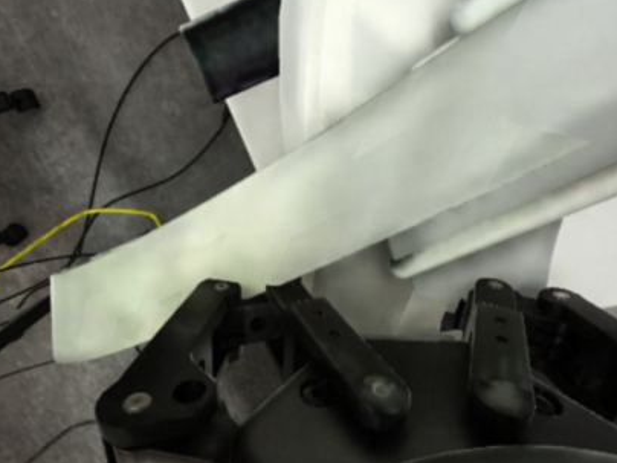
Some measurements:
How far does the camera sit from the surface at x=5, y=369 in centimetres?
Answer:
roughly 114.1 cm
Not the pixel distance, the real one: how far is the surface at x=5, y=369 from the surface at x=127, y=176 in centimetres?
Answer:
roughly 77.6 cm
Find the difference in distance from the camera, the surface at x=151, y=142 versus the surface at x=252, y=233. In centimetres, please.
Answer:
roughly 85.8 cm
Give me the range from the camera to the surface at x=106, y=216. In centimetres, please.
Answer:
roughly 102.1 cm
